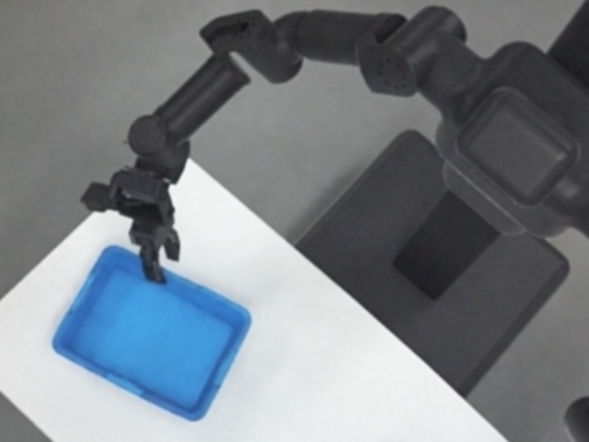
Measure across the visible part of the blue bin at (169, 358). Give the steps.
Real span ≈ 31.9 cm
Opposite edges: (77, 294), (228, 369)
Apparent span = √((228 − 77)² + (369 − 294)²) = 169 px
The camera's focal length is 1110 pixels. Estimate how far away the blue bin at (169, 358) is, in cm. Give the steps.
Distance from the camera = focal length × real span / apparent span = 1110 × 31.9 / 169 = 209.5 cm
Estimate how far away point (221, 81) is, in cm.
186.8
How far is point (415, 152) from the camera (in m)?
2.87
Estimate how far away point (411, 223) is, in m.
2.81
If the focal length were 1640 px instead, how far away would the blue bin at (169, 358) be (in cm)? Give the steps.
Distance from the camera = focal length × real span / apparent span = 1640 × 31.9 / 169 = 309.6 cm
